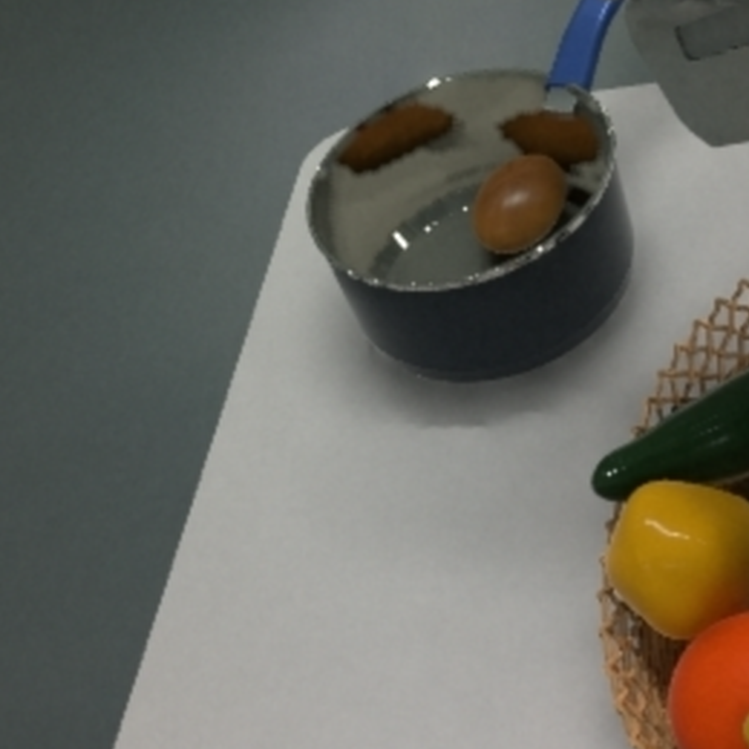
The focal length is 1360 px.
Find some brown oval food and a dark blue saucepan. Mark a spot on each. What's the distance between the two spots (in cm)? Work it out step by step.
Brown oval food: pixel (540, 191), depth ≈ 76.5 cm
Dark blue saucepan: pixel (393, 252), depth ≈ 81.4 cm
Offset in the image plane ≈ 8.9 cm
Depth offset = 81.4 − 76.5 = 4.9 cm
Straight-line distance = √(offset in the image plane² + depth offset²) = √(8.9² + 4.9²) = 10.2 cm
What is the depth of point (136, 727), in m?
0.643
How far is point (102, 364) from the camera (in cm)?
199.4
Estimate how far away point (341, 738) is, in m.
0.607
